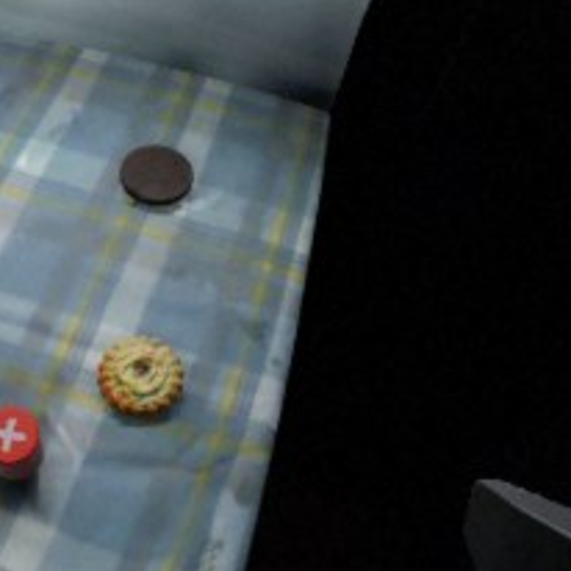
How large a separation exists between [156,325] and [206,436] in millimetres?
67

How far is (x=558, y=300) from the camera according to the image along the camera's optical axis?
0.693 m

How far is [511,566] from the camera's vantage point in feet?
0.319

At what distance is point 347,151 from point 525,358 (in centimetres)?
30.3

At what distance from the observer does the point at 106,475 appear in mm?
322

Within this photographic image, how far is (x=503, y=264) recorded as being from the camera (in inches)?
30.10

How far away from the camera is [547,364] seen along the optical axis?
73.6 centimetres

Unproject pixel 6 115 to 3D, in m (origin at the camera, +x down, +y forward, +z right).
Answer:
(-0.115, 0.423, -0.178)

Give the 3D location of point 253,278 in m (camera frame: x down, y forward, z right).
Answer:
(-0.004, 0.399, -0.018)

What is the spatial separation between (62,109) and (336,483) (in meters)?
0.860

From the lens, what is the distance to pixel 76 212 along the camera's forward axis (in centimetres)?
39.5

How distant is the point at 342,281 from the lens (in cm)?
93.5

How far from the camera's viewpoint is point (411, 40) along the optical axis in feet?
2.019
